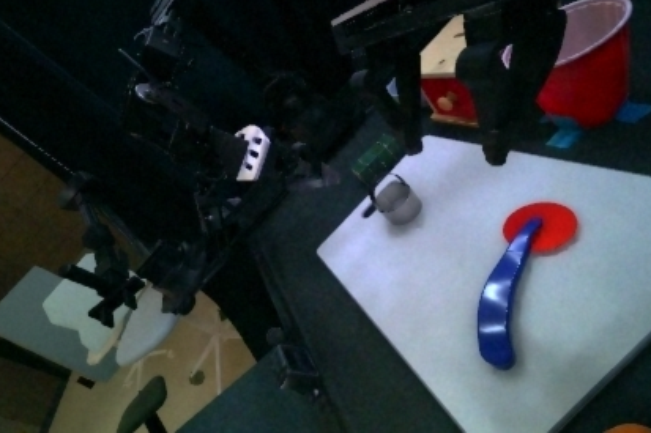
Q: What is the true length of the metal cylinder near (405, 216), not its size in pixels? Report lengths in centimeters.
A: 8 centimeters
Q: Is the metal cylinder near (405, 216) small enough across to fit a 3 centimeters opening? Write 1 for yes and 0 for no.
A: 0
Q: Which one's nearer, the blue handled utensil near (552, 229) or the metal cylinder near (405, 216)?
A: the blue handled utensil
